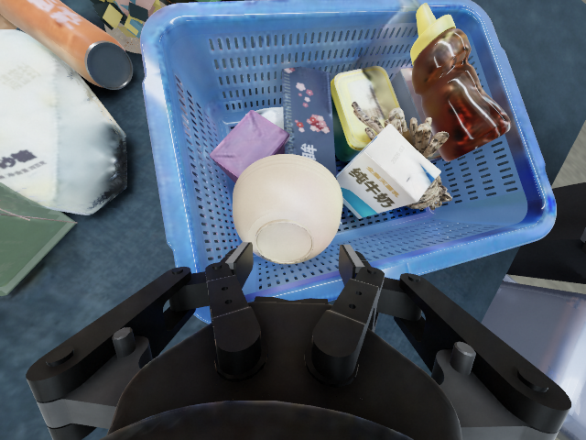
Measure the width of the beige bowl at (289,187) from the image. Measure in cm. 10.0 cm.
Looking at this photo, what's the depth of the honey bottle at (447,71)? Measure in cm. 18.5 cm.
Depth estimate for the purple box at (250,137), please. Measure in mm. 196 mm.
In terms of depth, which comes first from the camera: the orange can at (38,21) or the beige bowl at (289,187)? The beige bowl.
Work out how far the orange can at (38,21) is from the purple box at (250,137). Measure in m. 0.246 m.
